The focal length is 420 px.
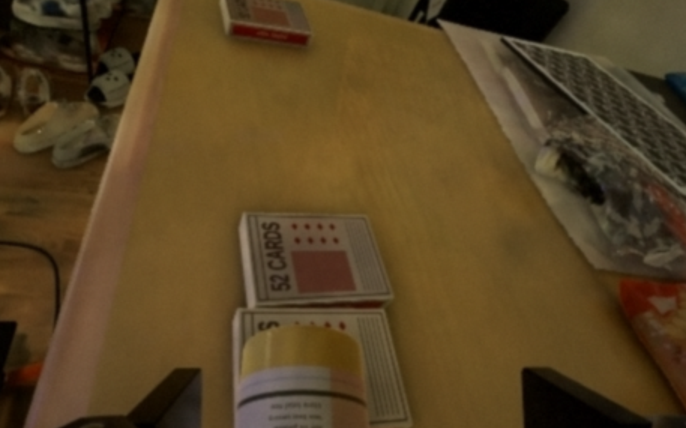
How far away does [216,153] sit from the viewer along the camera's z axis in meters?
0.313

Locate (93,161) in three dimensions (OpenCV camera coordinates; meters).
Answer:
(-0.733, -0.155, 1.165)

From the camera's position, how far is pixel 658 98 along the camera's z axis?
669 millimetres

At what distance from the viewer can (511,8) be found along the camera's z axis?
106.7cm

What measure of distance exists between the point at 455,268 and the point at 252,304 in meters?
0.167

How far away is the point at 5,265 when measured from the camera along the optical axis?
2.999ft

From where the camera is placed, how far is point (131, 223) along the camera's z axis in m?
0.253

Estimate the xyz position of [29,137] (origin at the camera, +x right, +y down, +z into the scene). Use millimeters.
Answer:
(-862, -211, 1075)

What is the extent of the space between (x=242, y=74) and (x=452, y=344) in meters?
0.292

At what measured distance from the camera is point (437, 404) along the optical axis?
10.08 inches

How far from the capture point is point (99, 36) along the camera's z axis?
1.436m

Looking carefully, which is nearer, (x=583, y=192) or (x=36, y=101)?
(x=583, y=192)

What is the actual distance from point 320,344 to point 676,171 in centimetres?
47.8

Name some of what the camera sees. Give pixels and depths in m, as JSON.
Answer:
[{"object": "shoe", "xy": [69, 152], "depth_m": 1.092}, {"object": "clear plastic bag", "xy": [595, 161], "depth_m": 0.411}]

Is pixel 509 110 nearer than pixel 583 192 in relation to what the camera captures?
No

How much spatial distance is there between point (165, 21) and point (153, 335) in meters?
0.319

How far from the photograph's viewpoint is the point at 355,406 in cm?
16.7

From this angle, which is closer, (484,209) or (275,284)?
(275,284)
